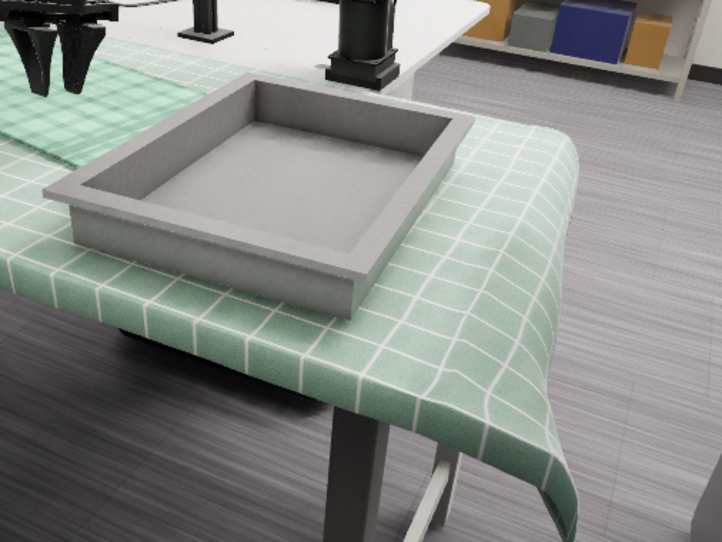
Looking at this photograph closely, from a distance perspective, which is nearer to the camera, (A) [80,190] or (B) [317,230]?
(A) [80,190]

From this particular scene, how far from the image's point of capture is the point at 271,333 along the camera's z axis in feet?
1.917

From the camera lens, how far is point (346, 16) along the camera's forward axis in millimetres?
1072

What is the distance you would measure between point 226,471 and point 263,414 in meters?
0.171

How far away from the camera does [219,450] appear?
4.840 ft

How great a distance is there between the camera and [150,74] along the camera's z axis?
1.078 m

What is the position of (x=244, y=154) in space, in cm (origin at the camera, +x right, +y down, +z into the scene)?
(-13.3, -13.3, 85.6)

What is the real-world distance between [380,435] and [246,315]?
0.488 ft

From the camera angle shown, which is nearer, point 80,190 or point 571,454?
point 80,190

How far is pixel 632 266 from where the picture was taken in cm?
222.6

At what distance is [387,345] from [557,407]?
118.6cm

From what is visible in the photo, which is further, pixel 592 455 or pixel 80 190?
pixel 592 455

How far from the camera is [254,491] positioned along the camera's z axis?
1396mm

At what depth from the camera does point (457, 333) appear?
60.4 cm

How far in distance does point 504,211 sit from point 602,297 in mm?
1377

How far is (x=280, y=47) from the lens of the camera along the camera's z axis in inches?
49.55

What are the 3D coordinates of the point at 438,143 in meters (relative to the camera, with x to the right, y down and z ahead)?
(0.082, -0.134, 0.790)

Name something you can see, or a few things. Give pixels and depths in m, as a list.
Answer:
- tub [367,169]: 0.849 m
